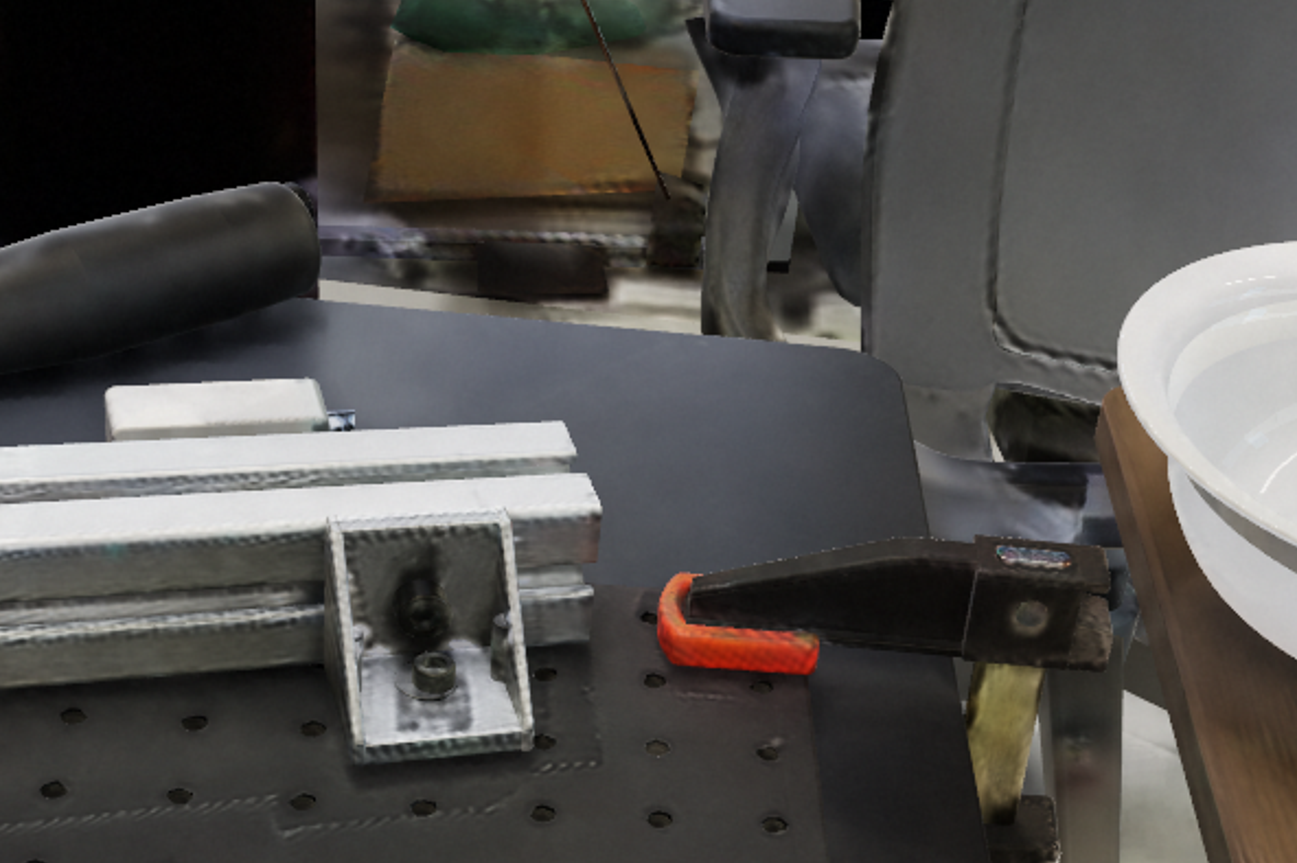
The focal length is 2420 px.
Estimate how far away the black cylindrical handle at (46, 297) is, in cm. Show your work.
True span ≈ 3.3 cm
Opposite edges: (32, 239), (63, 363)
Apparent span = sqrt((63 - 32)^2 + (363 - 239)^2) = 128 px
Distance = focal length * true span / apparent span = 2420 * 3.3 / 128 = 62.4 cm
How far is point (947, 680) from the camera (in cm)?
61.0
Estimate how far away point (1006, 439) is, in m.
1.35
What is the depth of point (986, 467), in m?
1.27
